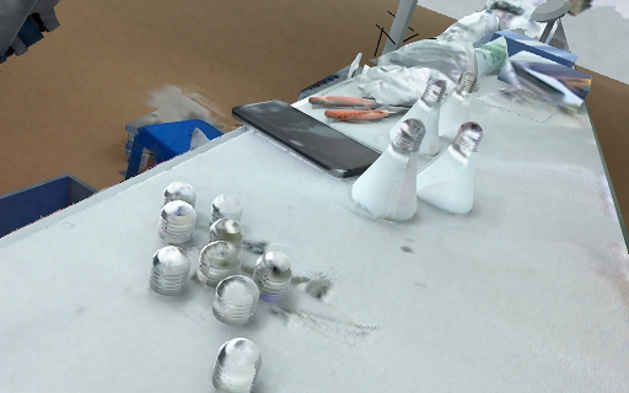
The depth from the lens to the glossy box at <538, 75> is 1.20 m.
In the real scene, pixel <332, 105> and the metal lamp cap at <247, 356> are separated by 0.51 m, point to point.
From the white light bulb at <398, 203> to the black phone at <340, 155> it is 0.11 m.
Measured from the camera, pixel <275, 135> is 0.55 m away.
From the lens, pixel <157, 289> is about 0.31 m away.
